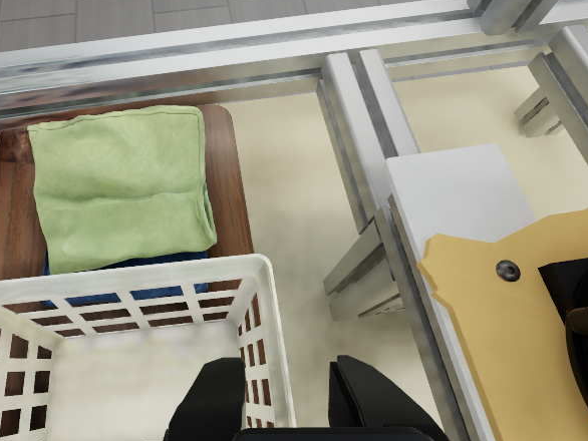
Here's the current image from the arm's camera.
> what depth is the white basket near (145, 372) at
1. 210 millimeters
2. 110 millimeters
1
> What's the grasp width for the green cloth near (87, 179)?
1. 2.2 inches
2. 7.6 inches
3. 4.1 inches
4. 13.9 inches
3
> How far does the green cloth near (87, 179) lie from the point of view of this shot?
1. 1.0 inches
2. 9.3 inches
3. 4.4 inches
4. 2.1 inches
2
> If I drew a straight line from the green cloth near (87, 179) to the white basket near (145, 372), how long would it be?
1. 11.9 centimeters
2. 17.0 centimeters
1
